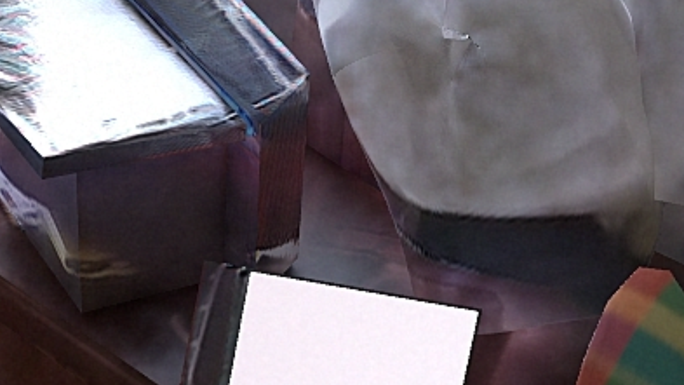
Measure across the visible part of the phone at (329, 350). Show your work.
Actual size ≈ 14.8 cm
Opposite edges: (191, 325), (467, 375)
Apparent size = √((467 - 191)² + (375 - 325)²) = 280 px
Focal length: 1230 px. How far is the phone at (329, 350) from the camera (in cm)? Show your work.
Depth = focal length · actual size / apparent size = 1230 · 14.8 / 280 = 65.0 cm
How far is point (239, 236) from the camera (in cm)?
72.3
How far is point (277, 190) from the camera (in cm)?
71.5
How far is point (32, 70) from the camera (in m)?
0.689
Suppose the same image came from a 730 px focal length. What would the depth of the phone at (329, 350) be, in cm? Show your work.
Depth = focal length · actual size / apparent size = 730 · 14.8 / 280 = 38.6 cm
